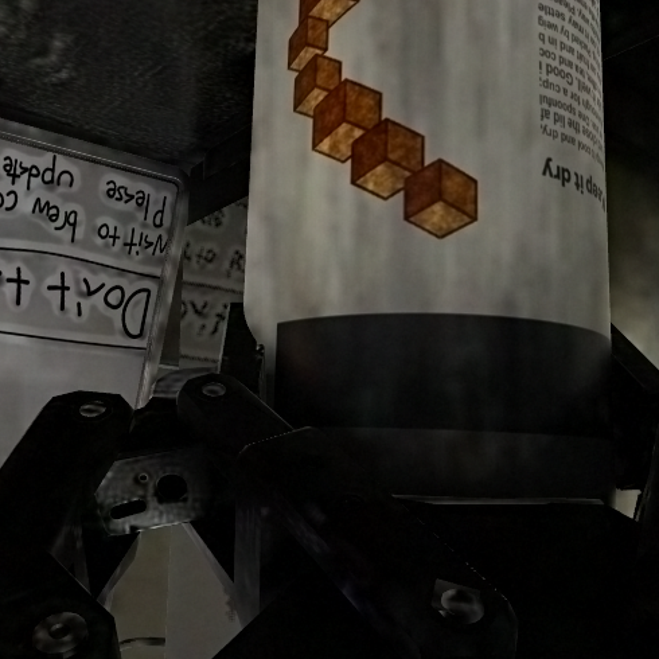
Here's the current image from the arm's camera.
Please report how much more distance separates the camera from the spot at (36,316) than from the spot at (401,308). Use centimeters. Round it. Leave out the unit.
28

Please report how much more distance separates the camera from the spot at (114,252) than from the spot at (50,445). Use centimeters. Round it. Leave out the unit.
32

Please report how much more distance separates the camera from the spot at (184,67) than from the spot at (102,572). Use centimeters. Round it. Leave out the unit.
22

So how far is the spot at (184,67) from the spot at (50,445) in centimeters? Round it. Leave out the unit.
27

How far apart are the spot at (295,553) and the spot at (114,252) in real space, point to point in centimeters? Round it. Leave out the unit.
35

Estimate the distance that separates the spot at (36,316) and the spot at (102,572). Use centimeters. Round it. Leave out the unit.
32

